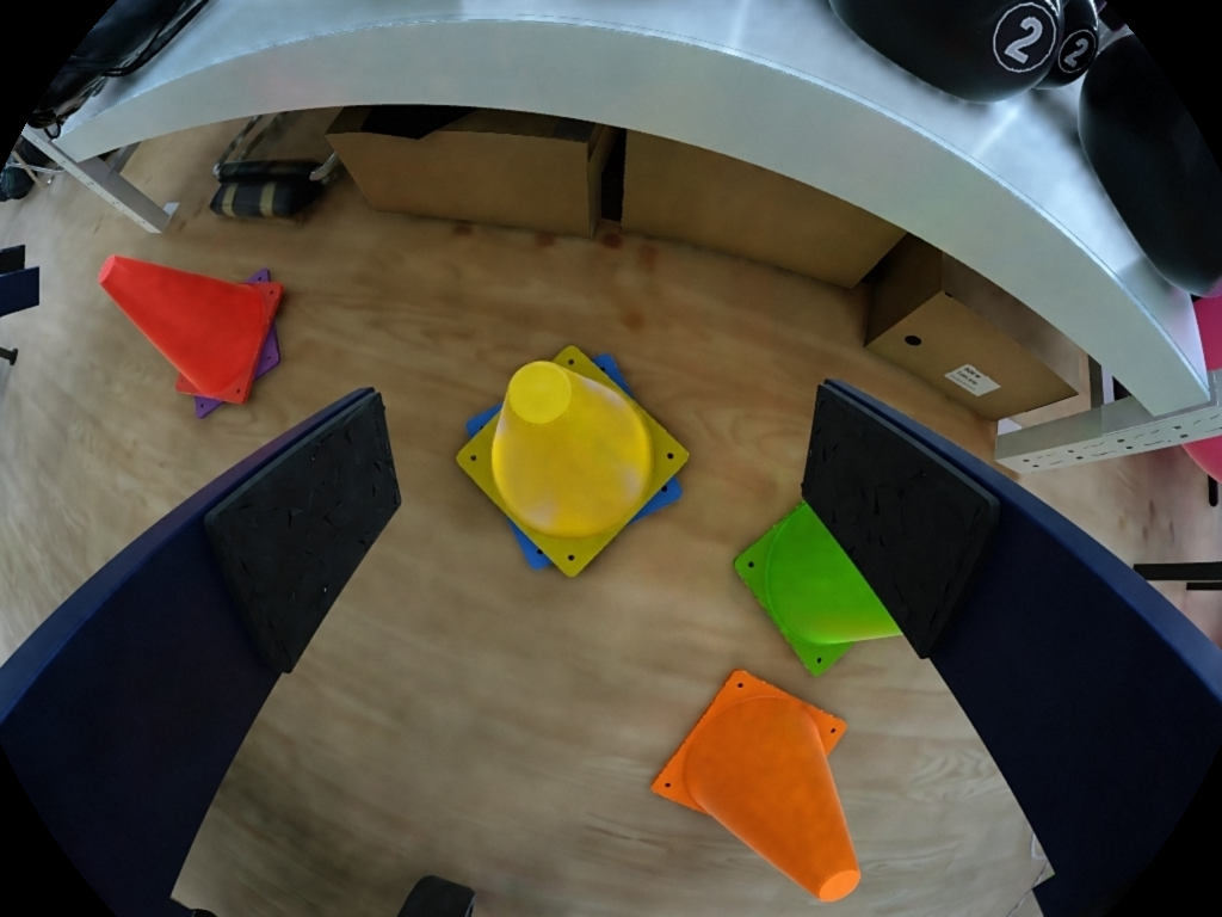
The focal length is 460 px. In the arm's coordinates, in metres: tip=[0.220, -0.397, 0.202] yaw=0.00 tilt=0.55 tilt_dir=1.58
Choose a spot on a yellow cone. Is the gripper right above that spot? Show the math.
Yellow cone: at (574, 449)
Spot straight below the gripper: (602, 498)
Gap right in the image ≈ -0.012 m
Gap up in the image ≈ 0.018 m
Image right, in the arm's axes = (cos(yaw), sin(yaw)) = (cos(0.00), sin(0.00)) = (1.000, 0.000)
Image up, in the arm's axes = (-sin(yaw), cos(yaw)) = (0.000, 1.000)
Move = gap right × image right + gap up × image up = -0.012 × (1.000, 0.000) + 0.018 × (0.000, 1.000) = (-0.012, 0.018) m
New position = tip + move = (0.220, -0.397) + (-0.012, 0.018) = (0.208, -0.379) m
Length of the move = √((-0.012)² + 0.018²) = 0.022 m
Lined up (within 0.02 m)? 0.022 ≥ 0.02, so no
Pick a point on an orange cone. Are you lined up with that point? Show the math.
Orange cone: at (754, 748)
Spot straight below the gripper: (602, 498)
Gap right in the image ≈ 0.102 m
Gap up in the image ≈ -0.179 m
Image right, in the arm's axes = (cos(yaw), sin(yaw)) = (cos(0.00), sin(0.00)) = (1.000, 0.000)
Image up, in the arm's axes = (-sin(yaw), cos(yaw)) = (0.000, 1.000)
Move = gap right × image right + gap up × image up = 0.102 × (1.000, 0.000) + (-0.179) × (0.000, 1.000) = (0.102, -0.179) m
New position = tip + move = (0.220, -0.397) + (0.102, -0.179) = (0.322, -0.576) m
Length of the move = √(0.102² + (-0.179)²) = 0.206 m
Lined up (within 0.02 m)? 0.206 ≥ 0.02, so no
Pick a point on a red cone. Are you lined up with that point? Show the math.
Red cone: at (223, 349)
Spot straight below the gripper: (602, 498)
Gap right in the image ≈ -0.352 m
Gap up in the image ≈ 0.137 m
Image right, in the arm's axes = (cos(yaw), sin(yaw)) = (cos(0.00), sin(0.00)) = (1.000, 0.000)
Image up, in the arm's axes = (-sin(yaw), cos(yaw)) = (0.000, 1.000)
Move = gap right × image right + gap up × image up = -0.352 × (1.000, 0.000) + 0.137 × (0.000, 1.000) = (-0.352, 0.137) m
New position = tip + move = (0.220, -0.397) + (-0.352, 0.137) = (-0.132, -0.260) m
Length of the move = √((-0.352)² + 0.137²) = 0.378 m
Lined up (within 0.02 m)? 0.378 ≥ 0.02, so no
